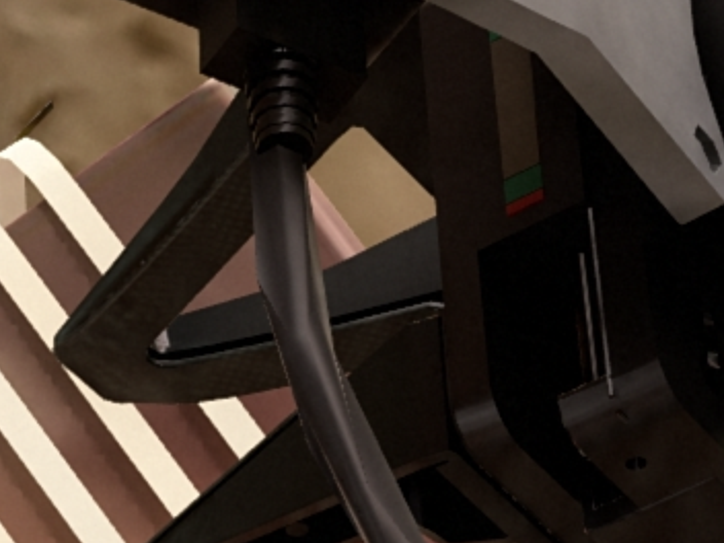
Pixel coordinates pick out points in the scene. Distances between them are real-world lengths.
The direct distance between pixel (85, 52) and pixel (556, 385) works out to 70.4 cm.
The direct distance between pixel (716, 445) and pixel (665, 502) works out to 1.1 cm.
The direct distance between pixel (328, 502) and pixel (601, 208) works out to 4.7 cm.
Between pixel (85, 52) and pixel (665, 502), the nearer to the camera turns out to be pixel (665, 502).
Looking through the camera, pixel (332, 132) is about 55.2 cm away.
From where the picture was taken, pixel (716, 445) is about 48.2 cm away.
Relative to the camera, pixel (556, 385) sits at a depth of 50.4 cm.
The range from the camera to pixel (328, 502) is 50.3 cm.
